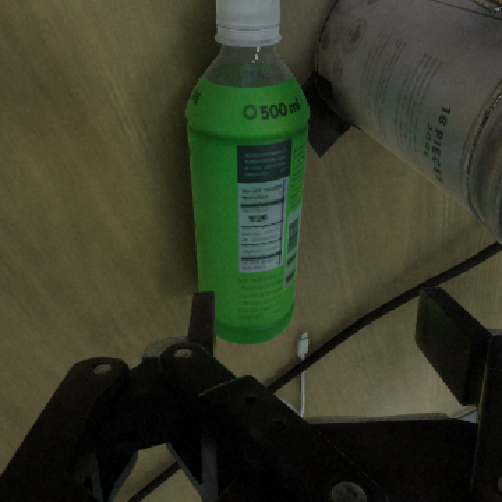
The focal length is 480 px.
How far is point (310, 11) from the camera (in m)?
0.272
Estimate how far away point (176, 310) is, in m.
0.369
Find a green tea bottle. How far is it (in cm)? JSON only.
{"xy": [264, 137], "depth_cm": 23.3}
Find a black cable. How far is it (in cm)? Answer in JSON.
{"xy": [321, 353], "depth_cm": 43.7}
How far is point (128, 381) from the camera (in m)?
0.114
